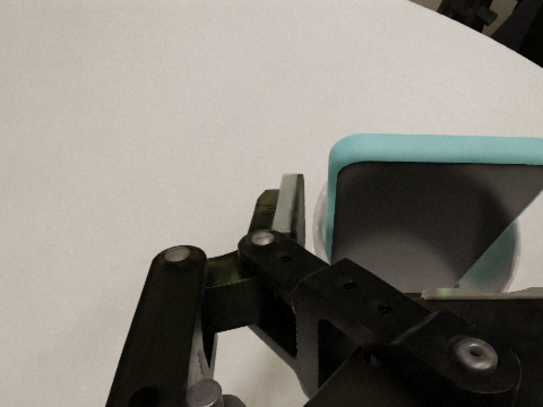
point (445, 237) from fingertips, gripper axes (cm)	right 1.1, then down 2.8, then forward 0.7
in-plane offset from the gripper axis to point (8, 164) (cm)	left 23.2, then down 4.4
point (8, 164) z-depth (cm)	29.4
